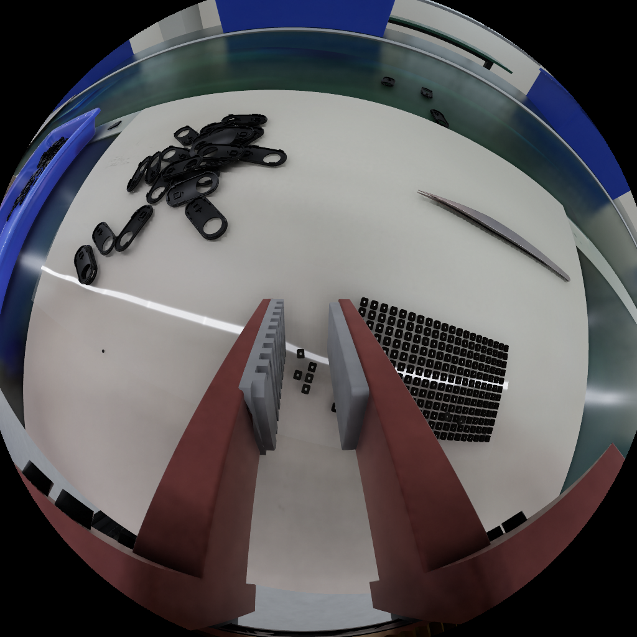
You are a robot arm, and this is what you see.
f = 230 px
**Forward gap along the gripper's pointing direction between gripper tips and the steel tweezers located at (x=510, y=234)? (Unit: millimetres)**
45 mm

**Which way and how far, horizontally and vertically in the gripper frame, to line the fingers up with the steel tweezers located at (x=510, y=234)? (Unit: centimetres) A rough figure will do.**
13 cm right; 4 cm up

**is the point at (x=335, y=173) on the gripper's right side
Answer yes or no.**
yes

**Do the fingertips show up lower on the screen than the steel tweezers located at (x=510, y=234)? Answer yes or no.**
yes

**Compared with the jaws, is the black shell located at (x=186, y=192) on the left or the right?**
left

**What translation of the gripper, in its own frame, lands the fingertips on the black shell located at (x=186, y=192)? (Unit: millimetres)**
65 mm left; 55 mm up; 55 mm forward

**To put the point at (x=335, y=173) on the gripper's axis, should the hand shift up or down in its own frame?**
up

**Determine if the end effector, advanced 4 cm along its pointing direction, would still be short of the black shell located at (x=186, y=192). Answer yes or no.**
yes

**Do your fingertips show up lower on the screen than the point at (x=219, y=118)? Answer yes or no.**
yes

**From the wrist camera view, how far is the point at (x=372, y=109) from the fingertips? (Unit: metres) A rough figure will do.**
0.18 m

